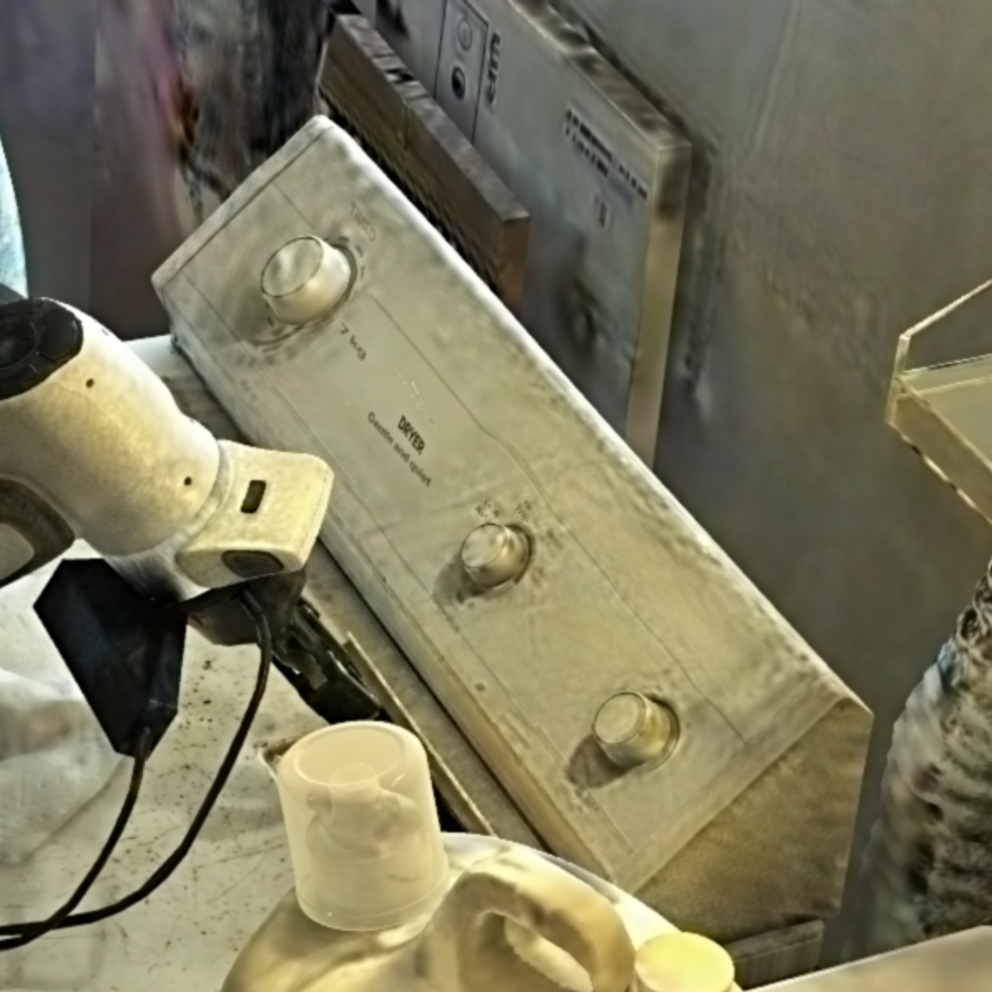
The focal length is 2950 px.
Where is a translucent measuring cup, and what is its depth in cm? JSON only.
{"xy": [366, 836], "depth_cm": 120.3}
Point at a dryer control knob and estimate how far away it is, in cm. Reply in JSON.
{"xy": [293, 288], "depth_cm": 196.6}
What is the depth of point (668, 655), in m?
1.671
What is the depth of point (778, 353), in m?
2.175
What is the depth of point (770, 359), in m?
2.188
